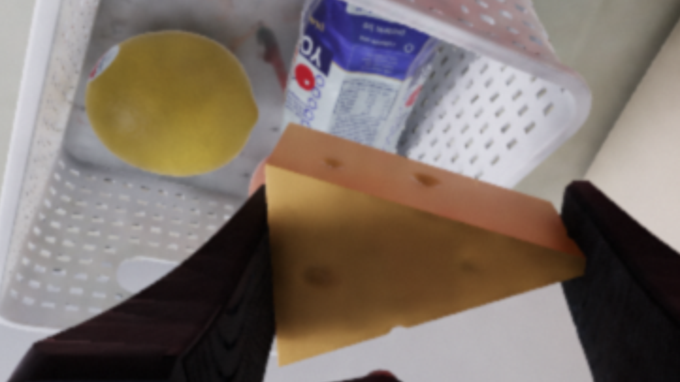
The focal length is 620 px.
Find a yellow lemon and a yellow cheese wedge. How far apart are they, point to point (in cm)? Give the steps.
Yellow lemon: pixel (206, 100), depth ~ 22.3 cm
Yellow cheese wedge: pixel (390, 262), depth ~ 13.0 cm
Gap across the image ~ 7.9 cm
Depth gap = 22.3 - 13.0 = 9.3 cm
Distance = sqrt(gap across the image**2 + depth gap**2) = sqrt(7.9**2 + 9.3**2) = 12.2 cm
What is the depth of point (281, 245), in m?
0.13
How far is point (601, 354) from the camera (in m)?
0.12
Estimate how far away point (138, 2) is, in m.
0.24
